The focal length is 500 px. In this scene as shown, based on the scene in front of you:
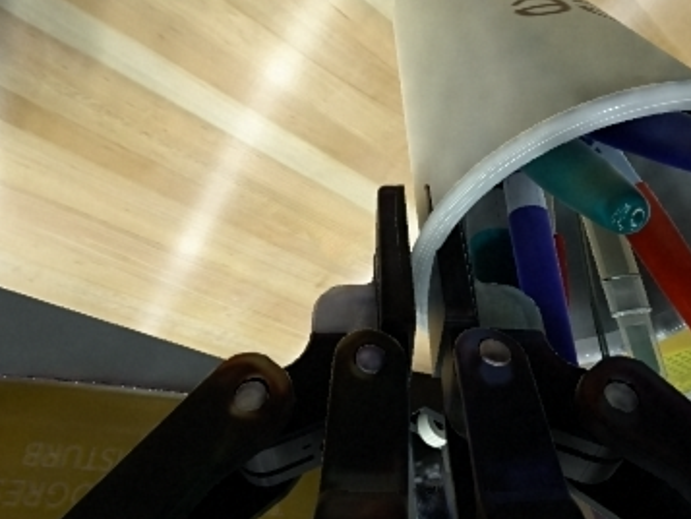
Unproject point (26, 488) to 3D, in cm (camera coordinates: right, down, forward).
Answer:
(-57.2, 38.2, 106.6)

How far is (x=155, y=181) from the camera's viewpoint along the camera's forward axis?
0.373 metres

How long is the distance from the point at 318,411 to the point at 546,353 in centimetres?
4.0

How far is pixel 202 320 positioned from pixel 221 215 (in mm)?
146

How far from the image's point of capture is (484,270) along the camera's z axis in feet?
0.451

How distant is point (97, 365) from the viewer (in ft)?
4.045

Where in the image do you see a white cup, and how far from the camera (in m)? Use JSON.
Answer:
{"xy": [504, 76], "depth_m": 0.101}

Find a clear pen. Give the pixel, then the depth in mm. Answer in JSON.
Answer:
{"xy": [610, 266], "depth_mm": 138}

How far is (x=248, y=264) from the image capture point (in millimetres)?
452

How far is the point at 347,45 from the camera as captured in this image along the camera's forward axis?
29.0 centimetres

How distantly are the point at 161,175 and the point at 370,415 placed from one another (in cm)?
33.1

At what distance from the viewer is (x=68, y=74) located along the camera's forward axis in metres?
0.302

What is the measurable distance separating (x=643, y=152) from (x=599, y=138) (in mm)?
11

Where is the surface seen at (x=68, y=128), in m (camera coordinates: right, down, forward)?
(-0.182, -0.092, 0.334)

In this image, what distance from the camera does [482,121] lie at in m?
0.099

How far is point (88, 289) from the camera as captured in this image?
1.538 feet
